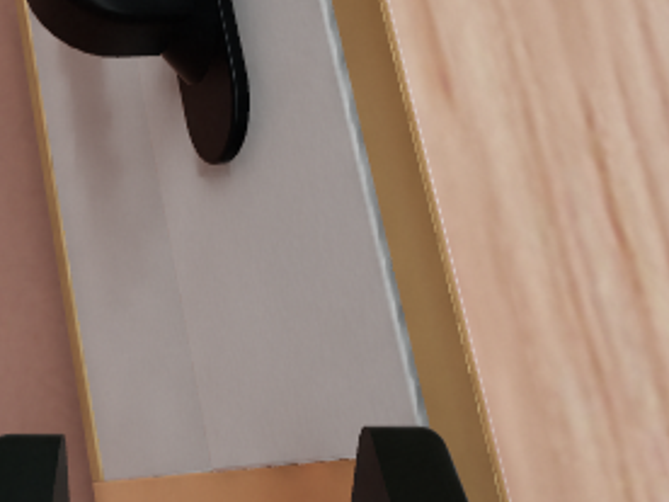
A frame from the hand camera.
For this image, determine the depth of the point at (393, 161). Report lengths in m. Digits only.
0.130
From where this photo was taken, how far away is the point at (323, 498) (m)? Digits only.
0.158
0.2 m — is the point at (18, 326) closer than that to the camera?
No.
Of the point at (117, 275) and the point at (294, 52), which has the smaller depth?
point at (294, 52)
